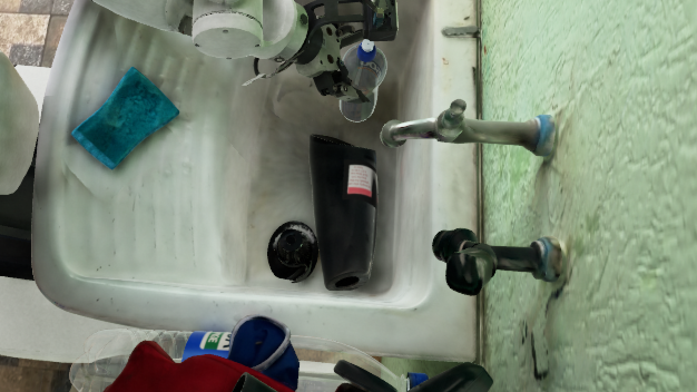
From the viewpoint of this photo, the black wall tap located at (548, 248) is 15.8 in away.
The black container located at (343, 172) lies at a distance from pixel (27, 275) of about 26.5 in.
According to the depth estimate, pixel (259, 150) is 35.2 in from the camera.
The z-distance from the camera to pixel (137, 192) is 25.1 in.
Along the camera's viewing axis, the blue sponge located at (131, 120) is 24.7 in out.
